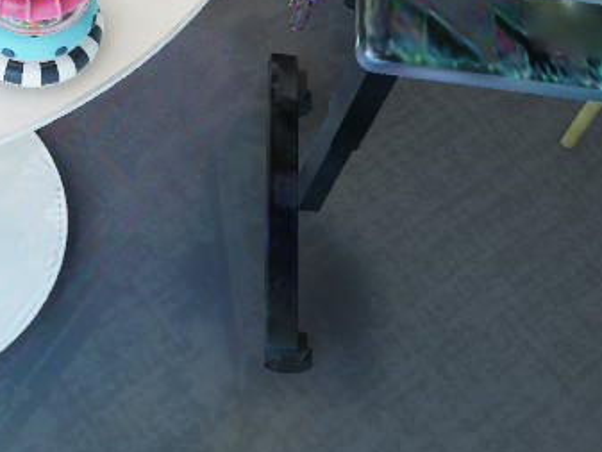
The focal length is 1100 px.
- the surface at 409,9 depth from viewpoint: 3.2 feet
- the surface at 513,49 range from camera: 3.3 feet
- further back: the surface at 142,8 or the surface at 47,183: The surface at 47,183
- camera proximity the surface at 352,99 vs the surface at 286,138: The surface at 352,99
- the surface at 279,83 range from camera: 6.3 feet
